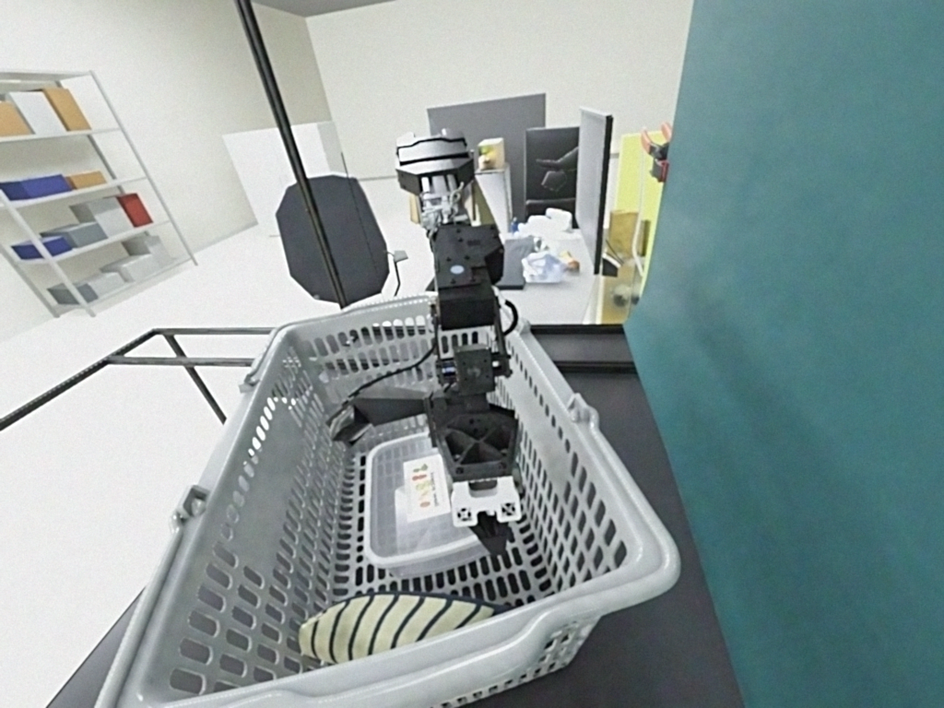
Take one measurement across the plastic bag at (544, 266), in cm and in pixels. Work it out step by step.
Actual size: about 14.0 cm
Edge pixels: (523, 266), (568, 266)
Size in the image = 568 - 523 = 45 px
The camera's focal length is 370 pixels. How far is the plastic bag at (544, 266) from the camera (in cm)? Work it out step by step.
Depth = focal length * actual size / size in the image = 370 * 14.0 / 45 = 115.1 cm
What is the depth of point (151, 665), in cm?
21.1
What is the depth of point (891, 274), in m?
0.227
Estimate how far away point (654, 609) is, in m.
0.417
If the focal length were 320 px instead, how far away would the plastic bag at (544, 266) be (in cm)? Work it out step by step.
Depth = focal length * actual size / size in the image = 320 * 14.0 / 45 = 99.6 cm
